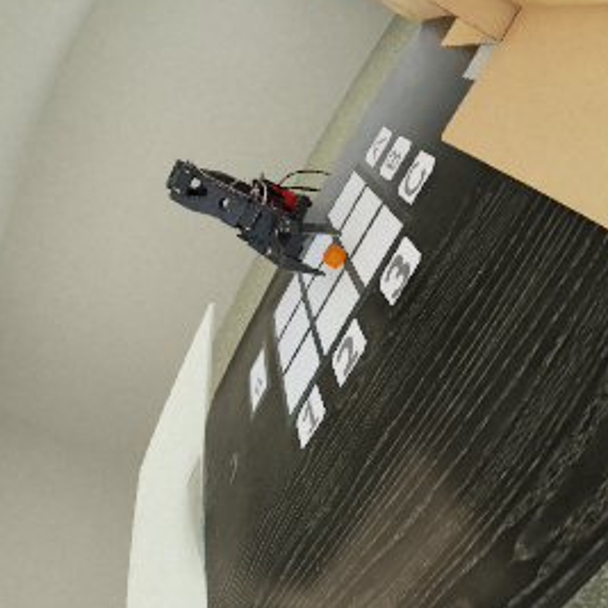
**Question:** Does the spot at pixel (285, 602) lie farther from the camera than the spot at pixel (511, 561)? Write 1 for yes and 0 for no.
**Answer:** 1

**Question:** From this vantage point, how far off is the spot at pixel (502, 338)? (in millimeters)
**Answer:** Approximately 353 mm.

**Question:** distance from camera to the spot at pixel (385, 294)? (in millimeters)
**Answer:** The depth is 553 mm.

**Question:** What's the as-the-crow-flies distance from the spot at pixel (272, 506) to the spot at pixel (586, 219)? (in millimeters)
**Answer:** They're about 500 mm apart.

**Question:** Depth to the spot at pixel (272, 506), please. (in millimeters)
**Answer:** It's 626 mm away.

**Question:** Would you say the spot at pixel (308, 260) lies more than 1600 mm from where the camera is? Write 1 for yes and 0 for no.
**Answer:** 0

